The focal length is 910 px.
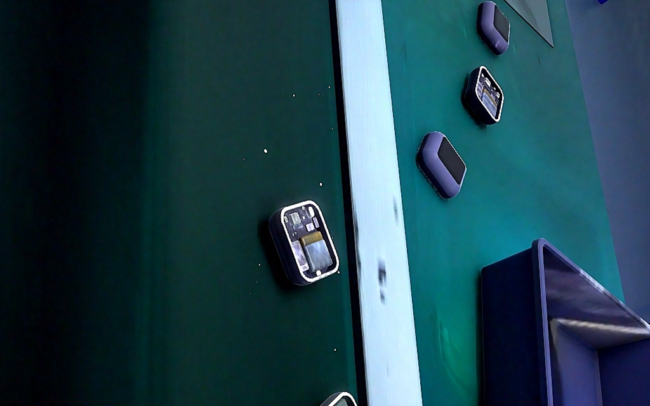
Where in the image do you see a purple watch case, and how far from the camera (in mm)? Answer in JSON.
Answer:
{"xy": [442, 169], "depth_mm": 662}

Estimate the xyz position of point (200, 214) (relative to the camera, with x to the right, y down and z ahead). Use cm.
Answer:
(-6.4, 0.6, 47.2)

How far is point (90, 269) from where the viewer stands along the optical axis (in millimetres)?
407

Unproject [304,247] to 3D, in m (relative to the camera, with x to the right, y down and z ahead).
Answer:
(-0.011, 0.025, 0.508)

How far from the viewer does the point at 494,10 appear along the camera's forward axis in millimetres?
827

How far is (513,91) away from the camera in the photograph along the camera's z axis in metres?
0.841

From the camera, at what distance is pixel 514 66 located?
0.861 metres

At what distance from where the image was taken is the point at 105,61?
0.454 meters

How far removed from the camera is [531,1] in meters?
0.947

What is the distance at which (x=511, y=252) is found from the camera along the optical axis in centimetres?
73.6

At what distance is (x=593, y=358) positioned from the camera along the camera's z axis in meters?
0.786

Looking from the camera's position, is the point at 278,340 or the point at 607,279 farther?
the point at 607,279

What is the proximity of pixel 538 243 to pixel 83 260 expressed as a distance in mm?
354

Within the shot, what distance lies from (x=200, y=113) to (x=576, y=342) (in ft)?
1.395

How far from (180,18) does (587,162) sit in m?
0.550

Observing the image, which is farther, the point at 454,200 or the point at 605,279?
the point at 605,279

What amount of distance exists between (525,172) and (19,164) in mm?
514

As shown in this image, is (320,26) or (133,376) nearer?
(133,376)
